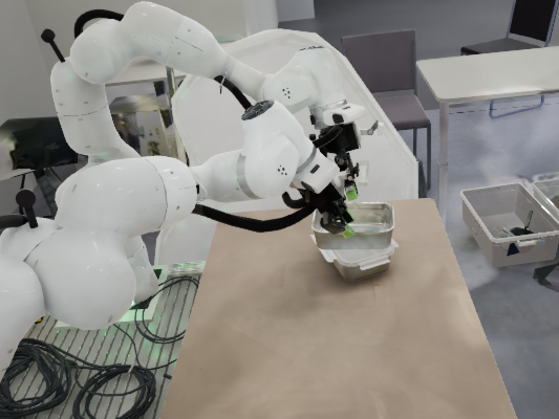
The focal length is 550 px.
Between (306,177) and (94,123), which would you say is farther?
(94,123)

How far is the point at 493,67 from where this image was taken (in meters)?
2.512

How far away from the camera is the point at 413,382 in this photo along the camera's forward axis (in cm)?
96.6

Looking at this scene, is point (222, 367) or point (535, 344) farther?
point (535, 344)

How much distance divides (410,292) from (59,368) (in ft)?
2.715

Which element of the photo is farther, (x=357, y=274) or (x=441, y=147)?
(x=441, y=147)

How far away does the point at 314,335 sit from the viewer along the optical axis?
110.0cm

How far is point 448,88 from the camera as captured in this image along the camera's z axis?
2.338m

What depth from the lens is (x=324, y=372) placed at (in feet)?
3.323

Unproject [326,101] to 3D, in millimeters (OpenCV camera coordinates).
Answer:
(104, -239, 1210)

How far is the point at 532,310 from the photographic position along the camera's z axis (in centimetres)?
235.9

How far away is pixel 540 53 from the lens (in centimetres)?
260.6

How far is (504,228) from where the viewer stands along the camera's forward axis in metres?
2.822

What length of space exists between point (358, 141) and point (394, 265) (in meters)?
0.299

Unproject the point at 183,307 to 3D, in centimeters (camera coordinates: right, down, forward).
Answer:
(-25.1, 25.5, 144.1)

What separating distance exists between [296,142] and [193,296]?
63.8 cm

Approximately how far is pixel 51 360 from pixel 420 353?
0.861m
